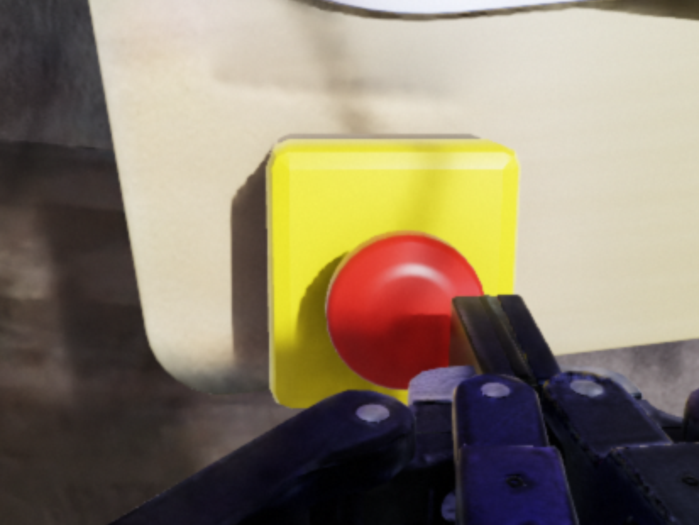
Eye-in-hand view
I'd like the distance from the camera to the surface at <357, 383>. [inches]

9.3 inches

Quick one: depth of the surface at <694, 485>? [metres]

0.095 metres

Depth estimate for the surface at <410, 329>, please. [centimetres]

19.8 centimetres

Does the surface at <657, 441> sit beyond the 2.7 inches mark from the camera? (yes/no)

Yes

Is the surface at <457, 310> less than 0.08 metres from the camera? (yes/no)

No

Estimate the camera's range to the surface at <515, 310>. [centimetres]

15.7 centimetres

